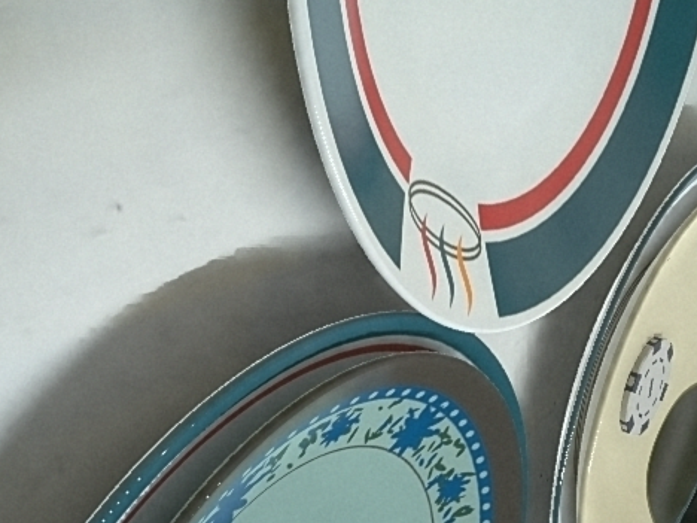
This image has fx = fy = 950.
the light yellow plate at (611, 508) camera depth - 353 mm
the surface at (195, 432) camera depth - 155 mm
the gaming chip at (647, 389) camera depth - 345 mm
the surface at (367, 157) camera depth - 175 mm
